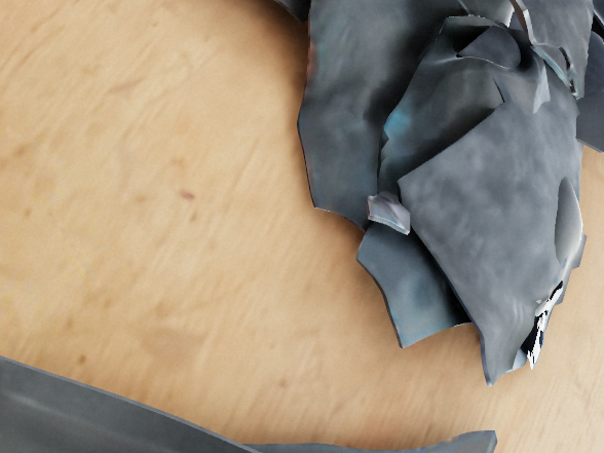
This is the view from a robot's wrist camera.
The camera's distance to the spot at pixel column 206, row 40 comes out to 0.12m.
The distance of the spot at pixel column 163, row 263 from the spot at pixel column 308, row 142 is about 0.05m.
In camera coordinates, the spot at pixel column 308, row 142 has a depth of 0.12m.
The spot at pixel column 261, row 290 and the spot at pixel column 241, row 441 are 0.03m apart.
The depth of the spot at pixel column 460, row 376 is 0.12m.
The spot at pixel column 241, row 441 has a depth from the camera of 0.10m.
